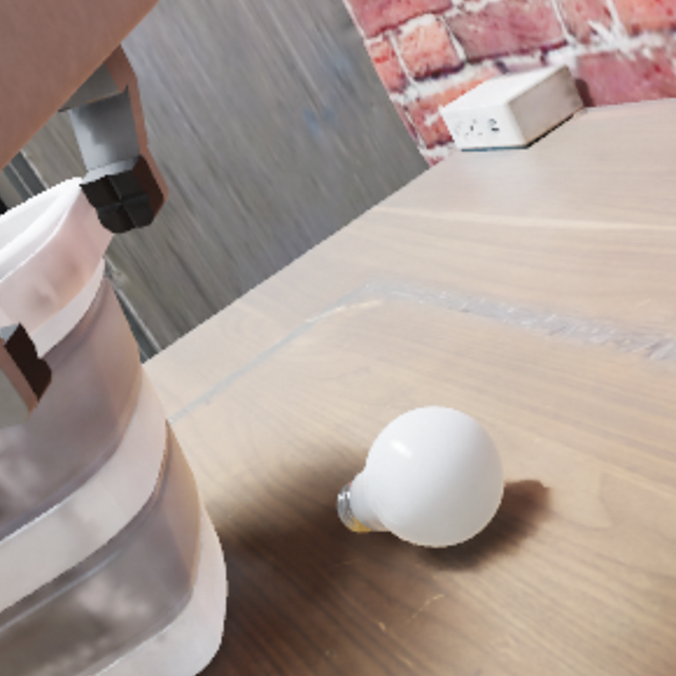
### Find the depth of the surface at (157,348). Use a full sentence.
The camera is separated from the surface at (157,348) by 221.1 centimeters.

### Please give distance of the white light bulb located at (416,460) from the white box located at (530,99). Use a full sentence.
The real-world distance between the white light bulb located at (416,460) and the white box located at (530,99) is approximately 60.9 centimeters.

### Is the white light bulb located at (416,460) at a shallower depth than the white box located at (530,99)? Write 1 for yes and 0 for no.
1

